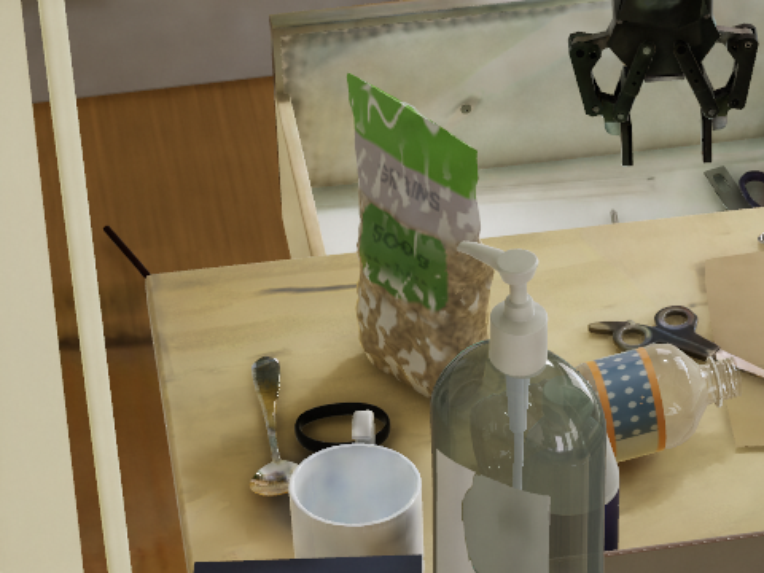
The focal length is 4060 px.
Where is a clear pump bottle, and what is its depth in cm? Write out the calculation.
Location: (505, 470)
Edges: (430, 407), (601, 407)
Size in the image = 601 − 430 = 171 px
Real size ≈ 9.3 cm
Depth = focal length × real size / size in the image = 4060 × 9.3 / 171 = 220.8 cm
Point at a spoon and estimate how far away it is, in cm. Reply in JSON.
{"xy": [269, 373], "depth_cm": 271.9}
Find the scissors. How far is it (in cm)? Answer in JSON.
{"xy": [697, 346], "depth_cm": 273.1}
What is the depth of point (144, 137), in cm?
452.5
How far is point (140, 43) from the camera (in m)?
4.544
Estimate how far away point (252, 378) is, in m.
2.722
